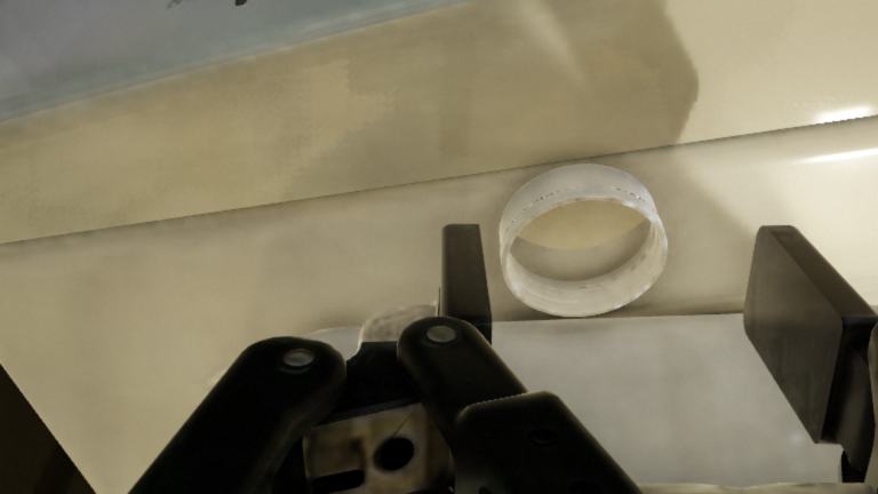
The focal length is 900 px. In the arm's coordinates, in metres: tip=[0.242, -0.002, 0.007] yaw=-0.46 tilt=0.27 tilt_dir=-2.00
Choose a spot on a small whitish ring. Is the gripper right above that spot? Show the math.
Small whitish ring: pixel (604, 208)
Going straight down, the gripper lands at: (591, 196)
Offset right in the picture ≈ 0.003 m
Offset up in the picture ≈ -0.003 m
Picture right, in the arm's axes = (cos(yaw), sin(yaw)) = (cos(-0.46), sin(-0.46)) = (0.896, -0.444)
Picture up, in the arm's axes = (-sin(yaw), cos(yaw)) = (0.444, 0.896)
Move = offset right × picture right + offset up × picture up = 0.003 × (0.896, -0.444) + (-0.003) × (0.444, 0.896) = (0.001, -0.004) m
Target = tip + move = (0.242, -0.002) + (0.001, -0.004) = (0.243, -0.006) m
Distance to move = √(0.001² + (-0.004)²) = 0.004 m
Lined up (within 0.02 m)? 0.004 < 0.02, so yes
